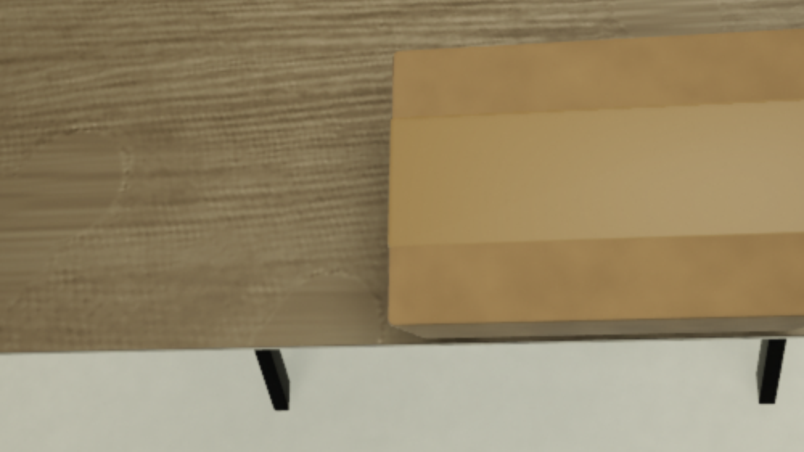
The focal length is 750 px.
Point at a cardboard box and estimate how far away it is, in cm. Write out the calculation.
Location: (545, 198)
Edges: (606, 40), (622, 334)
Apparent span = √((622 − 606)² + (334 − 40)²) = 294 px
Actual span ≈ 10.1 cm
Depth = focal length × actual span / apparent span = 750 × 10.1 / 294 = 25.8 cm
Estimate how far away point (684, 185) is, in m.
0.244
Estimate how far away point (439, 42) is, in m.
0.338
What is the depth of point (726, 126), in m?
0.248
